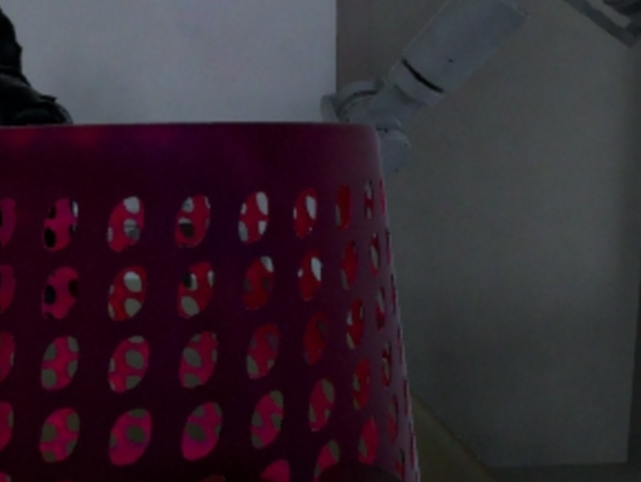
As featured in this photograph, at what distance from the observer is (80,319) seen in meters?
0.123

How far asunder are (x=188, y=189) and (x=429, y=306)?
1545mm

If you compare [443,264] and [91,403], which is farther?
[443,264]

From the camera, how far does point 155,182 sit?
125 mm

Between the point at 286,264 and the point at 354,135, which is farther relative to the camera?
the point at 354,135

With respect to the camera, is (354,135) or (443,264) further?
(443,264)

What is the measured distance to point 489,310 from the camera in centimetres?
168.6

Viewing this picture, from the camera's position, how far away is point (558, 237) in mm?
1701

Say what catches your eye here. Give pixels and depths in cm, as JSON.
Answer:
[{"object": "tied black bag", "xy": [1, 65], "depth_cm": 54.5}, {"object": "pink wastebasket", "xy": [250, 292], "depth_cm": 33.8}]

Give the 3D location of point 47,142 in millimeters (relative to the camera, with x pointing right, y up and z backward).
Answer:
(-72, 26, -118)

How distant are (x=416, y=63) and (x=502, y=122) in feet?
2.978

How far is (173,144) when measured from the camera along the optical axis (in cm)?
12.6

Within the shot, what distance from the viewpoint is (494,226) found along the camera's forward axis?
1.638 meters

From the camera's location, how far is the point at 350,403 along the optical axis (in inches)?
6.51

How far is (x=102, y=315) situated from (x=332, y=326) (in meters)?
0.068

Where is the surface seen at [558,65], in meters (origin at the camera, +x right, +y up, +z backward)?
(0.615, 0.501, -1.598)

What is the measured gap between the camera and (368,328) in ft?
0.572

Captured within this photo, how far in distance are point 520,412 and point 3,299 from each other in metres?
1.741
